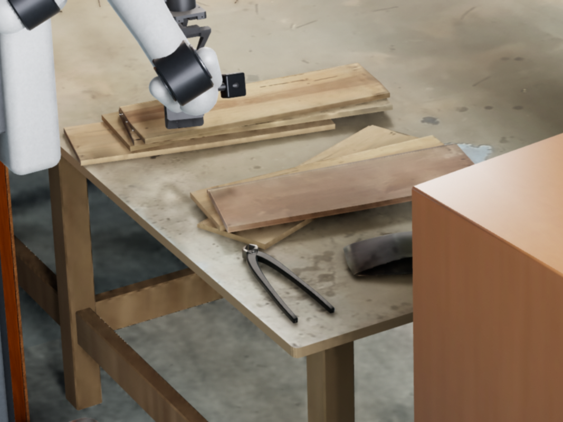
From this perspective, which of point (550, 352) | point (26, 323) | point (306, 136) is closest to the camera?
point (550, 352)

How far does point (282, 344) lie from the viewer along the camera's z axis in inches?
148.39

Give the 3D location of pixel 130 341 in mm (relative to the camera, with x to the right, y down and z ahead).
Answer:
(-334, 289, 5330)

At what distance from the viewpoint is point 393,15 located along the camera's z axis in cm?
491.4

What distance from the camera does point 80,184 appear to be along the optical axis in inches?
191.12

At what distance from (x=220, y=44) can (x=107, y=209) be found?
1.19 meters

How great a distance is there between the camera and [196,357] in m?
5.26

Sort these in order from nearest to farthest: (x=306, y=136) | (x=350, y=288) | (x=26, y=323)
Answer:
(x=350, y=288) < (x=306, y=136) < (x=26, y=323)

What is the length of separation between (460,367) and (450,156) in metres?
1.11

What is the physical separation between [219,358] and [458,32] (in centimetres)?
94.2

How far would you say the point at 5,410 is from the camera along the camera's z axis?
4.25m

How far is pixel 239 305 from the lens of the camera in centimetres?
387.3

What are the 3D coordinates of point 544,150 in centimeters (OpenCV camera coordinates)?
(35.4, -8.1, 323.6)

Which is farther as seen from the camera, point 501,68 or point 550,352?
point 501,68

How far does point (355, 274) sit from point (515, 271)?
0.93m

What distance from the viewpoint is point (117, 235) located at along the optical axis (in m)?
5.78

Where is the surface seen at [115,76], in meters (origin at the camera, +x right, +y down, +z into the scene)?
(-0.322, -0.262, 4.677)

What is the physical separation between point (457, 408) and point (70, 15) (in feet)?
6.50

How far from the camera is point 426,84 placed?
4608 millimetres

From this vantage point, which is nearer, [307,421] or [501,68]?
[501,68]

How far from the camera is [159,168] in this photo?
14.148 feet

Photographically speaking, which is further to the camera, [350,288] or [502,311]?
[350,288]

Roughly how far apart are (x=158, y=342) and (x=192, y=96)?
1652 mm
